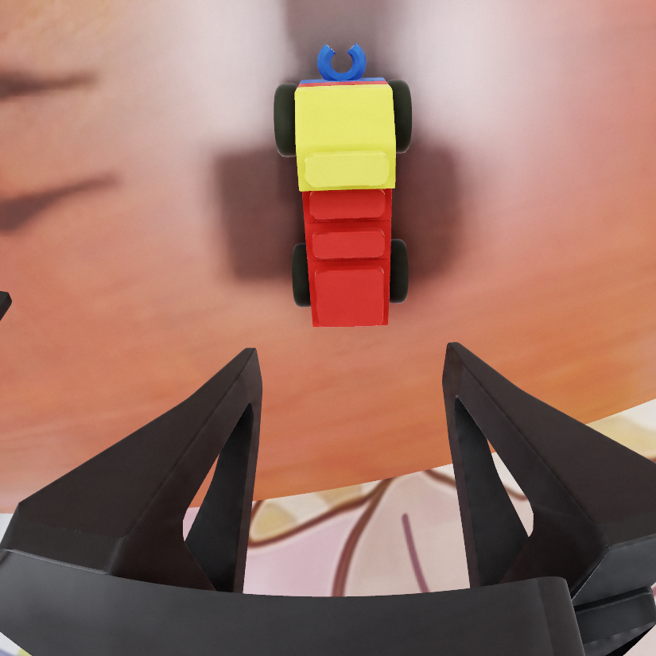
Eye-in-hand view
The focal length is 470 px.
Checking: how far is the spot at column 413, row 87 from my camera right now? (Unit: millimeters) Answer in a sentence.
The z-distance from the camera to the spot at column 413, row 87 is 165 mm.
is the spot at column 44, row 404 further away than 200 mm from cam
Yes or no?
yes
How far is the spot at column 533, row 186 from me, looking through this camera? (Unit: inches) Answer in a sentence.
Looking through the camera, the spot at column 533, row 186 is about 7.4 in away.
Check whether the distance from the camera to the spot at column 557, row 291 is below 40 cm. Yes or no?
yes
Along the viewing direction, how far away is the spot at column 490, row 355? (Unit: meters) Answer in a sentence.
The distance from the camera to the spot at column 490, row 355 is 0.250 m.
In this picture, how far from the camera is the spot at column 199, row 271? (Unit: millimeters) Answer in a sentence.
Seen from the camera, the spot at column 199, row 271 lies at a depth of 219 mm.
